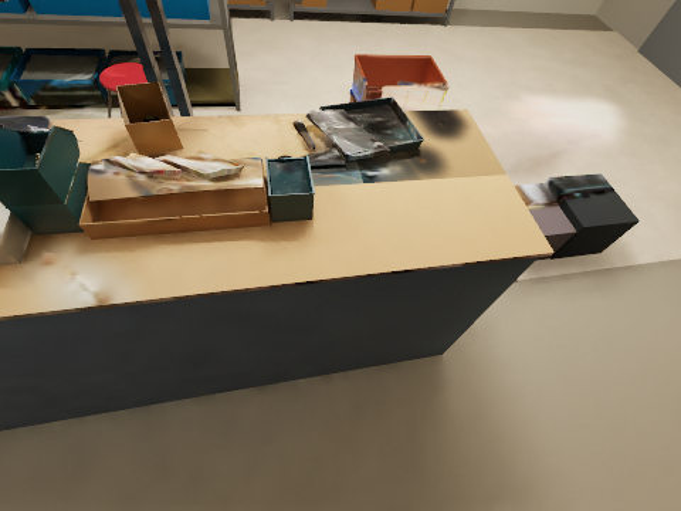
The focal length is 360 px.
Input: Estimate how far from the lens the teal tray near column 395, row 121 is. Use a full sentence.
Output: The teal tray near column 395, row 121 appears at a camera distance of 138.4 cm.
Input: What's the range from the camera to the spot at pixel column 413, row 351? Use a full sentence.
Output: From the lens, the spot at pixel column 413, row 351 is about 178.2 cm away.
Input: How far is the teal screw bin near column 71, row 212 from me, looking through this camera? Use a full sentence.
Output: The distance from the camera to the teal screw bin near column 71, row 212 is 94.2 cm.
Input: From the camera, how far is the brown cardboard box near column 139, row 108? Use a full sentence.
Output: Seen from the camera, the brown cardboard box near column 139, row 108 lies at a depth of 123.8 cm.
Input: How much extra depth does the spot at pixel column 155, row 383 have over the spot at pixel column 21, row 356? Use a full sentence.
Output: In this image, the spot at pixel column 155, row 383 is behind the spot at pixel column 21, row 356 by roughly 40.2 cm.
Input: What distance is the spot at pixel column 361, row 444 from the camera at? Use a full sentence.
Output: The depth at the spot at pixel column 361, row 444 is 168.0 cm.
Input: Tell me the distance from the viewpoint to the spot at pixel column 85, row 341. Use a full sentence.
Output: From the lens, the spot at pixel column 85, row 341 is about 105.4 cm away.
Input: Estimate how far from the lens the spot at pixel column 118, row 334 is. Use a full sentence.
Output: The photo places the spot at pixel column 118, row 334 at a depth of 105.5 cm.
